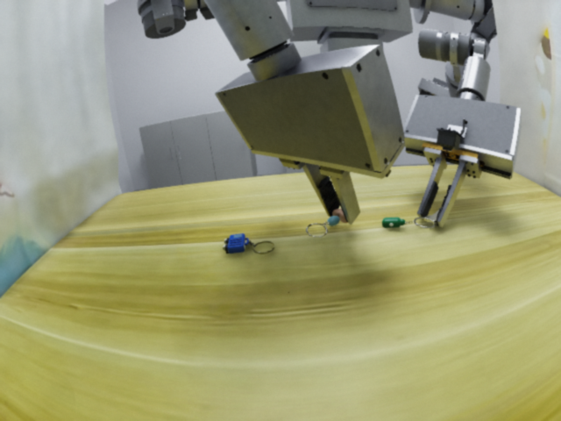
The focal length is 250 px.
<question>How far is point (285, 217) located from the blue charm at (238, 242) (cm)? Round it.</question>
<answer>About 9 cm.</answer>
<question>what is distance of the blue charm at (238, 242) to the camera
Give it in cm. Round it.</question>
<answer>The blue charm at (238, 242) sits about 28 cm away.</answer>
<question>Judging from the image, how far is point (338, 99) from point (260, 386) (cm)? Round it.</question>
<answer>Roughly 18 cm.</answer>
<question>Work out which of point (377, 411) and point (260, 386) is closer to the camera.</question>
<answer>Point (377, 411) is closest.</answer>
<question>Under 15 cm from the camera, point (285, 217)? (yes/no)</question>
<answer>no</answer>
<question>Let me know the depth of point (113, 414). Give it in cm. Round it.</question>
<answer>It's 10 cm away.</answer>
<question>Which is farther away in this picture, point (338, 99) or point (386, 324)?</question>
<answer>Point (386, 324) is further away.</answer>
